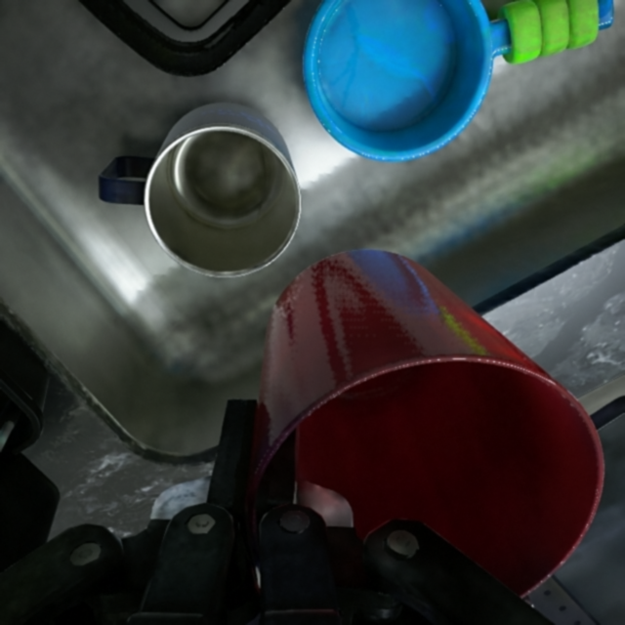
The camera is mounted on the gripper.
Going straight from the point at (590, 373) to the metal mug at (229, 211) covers 25.9 cm.
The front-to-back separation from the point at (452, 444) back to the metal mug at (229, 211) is 27.3 cm.
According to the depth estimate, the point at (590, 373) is 40.1 cm from the camera.
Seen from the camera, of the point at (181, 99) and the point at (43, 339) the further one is the point at (181, 99).
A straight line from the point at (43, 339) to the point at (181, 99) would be 18.3 cm long.
